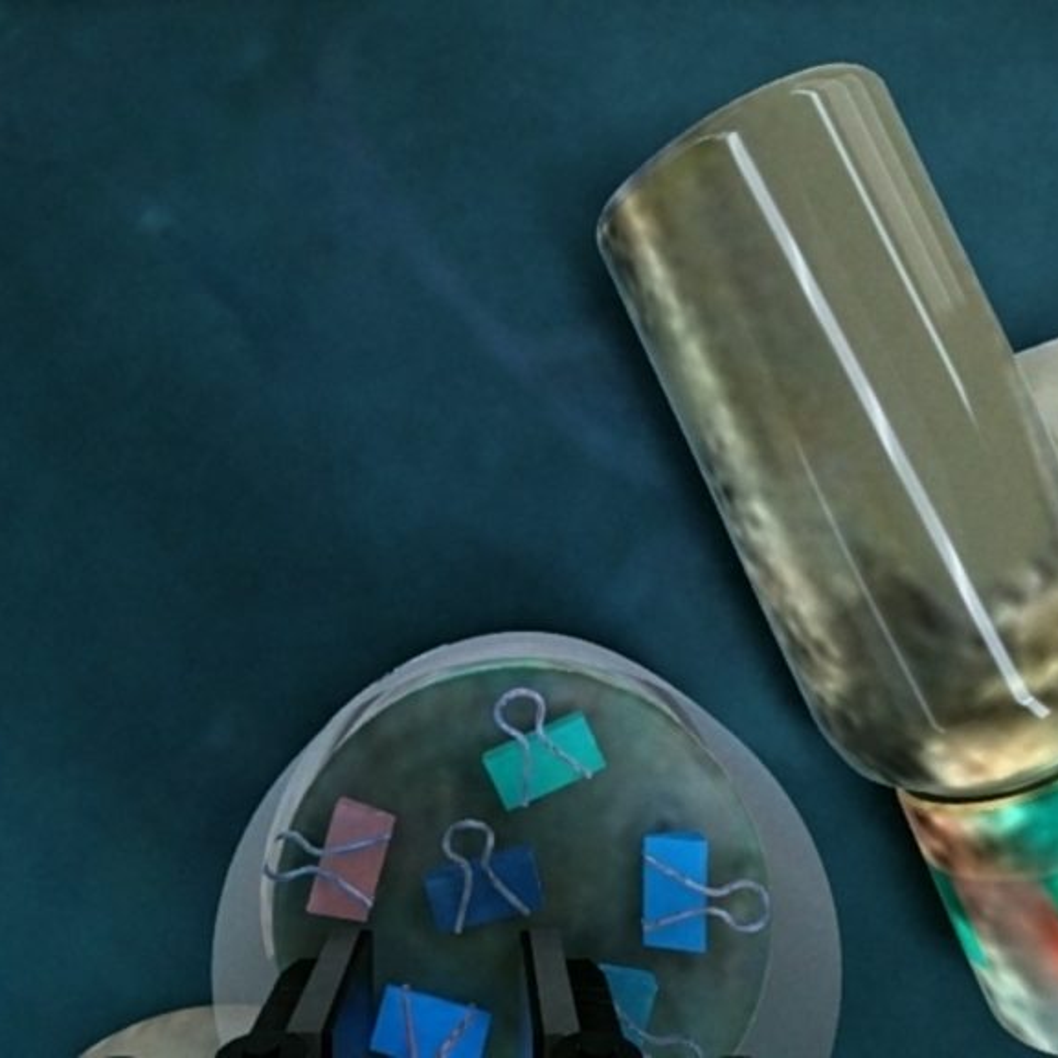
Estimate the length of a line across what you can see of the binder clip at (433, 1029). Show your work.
Actual size: about 1.9 cm
Opposite edges: (378, 1014), (484, 1044)
Apparent size = sqrt((484 - 378)^2 + (1044 - 1014)^2) = 110 px
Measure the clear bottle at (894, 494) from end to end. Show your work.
Actual size: about 12.6 cm
Opposite edges: (720, 110), (1026, 785)
Apparent size = sqrt((1026 - 720)^2 + (785 - 110)^2) = 741 px
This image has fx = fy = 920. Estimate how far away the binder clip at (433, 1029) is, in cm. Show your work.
Depth = focal length * actual size / apparent size = 920 * 1.9 / 110 = 15.9 cm
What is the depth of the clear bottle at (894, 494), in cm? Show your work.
Depth = focal length * actual size / apparent size = 920 * 12.6 / 741 = 15.6 cm
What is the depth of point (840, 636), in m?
0.165
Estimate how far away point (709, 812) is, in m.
0.164
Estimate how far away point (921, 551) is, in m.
0.154
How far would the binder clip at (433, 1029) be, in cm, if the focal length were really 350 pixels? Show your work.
Depth = focal length * actual size / apparent size = 350 * 1.9 / 110 = 6.0 cm
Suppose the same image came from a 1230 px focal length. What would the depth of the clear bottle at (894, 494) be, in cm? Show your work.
Depth = focal length * actual size / apparent size = 1230 * 12.6 / 741 = 20.9 cm
